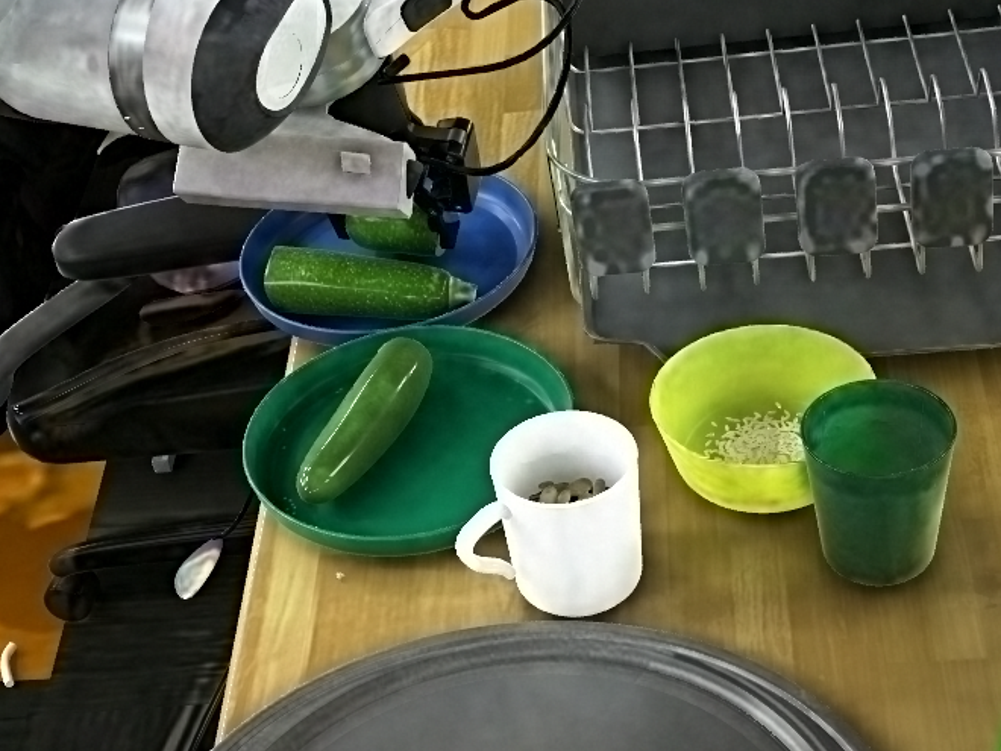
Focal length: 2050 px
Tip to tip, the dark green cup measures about 10.3 centimeters.
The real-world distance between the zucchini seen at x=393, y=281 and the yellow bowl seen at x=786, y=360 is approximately 24.7 centimeters.
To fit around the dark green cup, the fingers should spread 6.7 centimeters.
